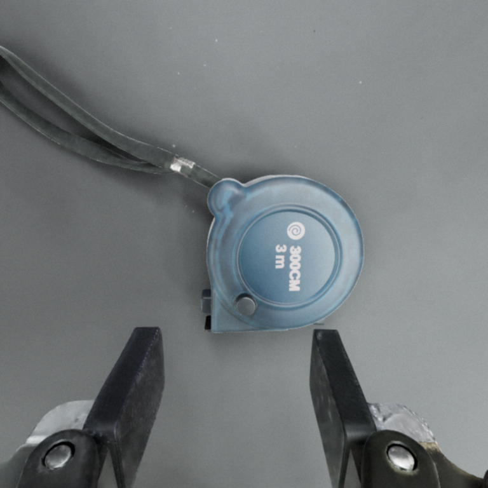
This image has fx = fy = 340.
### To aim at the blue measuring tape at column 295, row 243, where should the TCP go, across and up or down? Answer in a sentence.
In the wrist camera view, aligning the jaws with the blue measuring tape at column 295, row 243 takes a move of 22 millimeters to the right and 26 millimeters up.

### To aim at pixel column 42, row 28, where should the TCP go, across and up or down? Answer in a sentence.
In the wrist camera view, aligning the jaws with pixel column 42, row 28 takes a move of 74 millimeters to the left and 101 millimeters up.

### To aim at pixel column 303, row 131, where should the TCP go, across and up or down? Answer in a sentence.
In the wrist camera view, aligning the jaws with pixel column 303, row 131 takes a move of 29 millimeters to the right and 63 millimeters up.

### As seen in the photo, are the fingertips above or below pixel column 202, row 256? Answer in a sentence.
The fingertips appear below pixel column 202, row 256 in the photo.

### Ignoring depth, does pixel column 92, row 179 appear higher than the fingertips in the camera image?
Yes.

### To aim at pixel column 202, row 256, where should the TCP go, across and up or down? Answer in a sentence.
In the wrist camera view, aligning the jaws with pixel column 202, row 256 takes a move of 16 millimeters to the left and 9 millimeters up.

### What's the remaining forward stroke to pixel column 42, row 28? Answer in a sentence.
The forward offset of pixel column 42, row 28 from the gripper's fingertips along the gripper's axis is 60 millimeters.

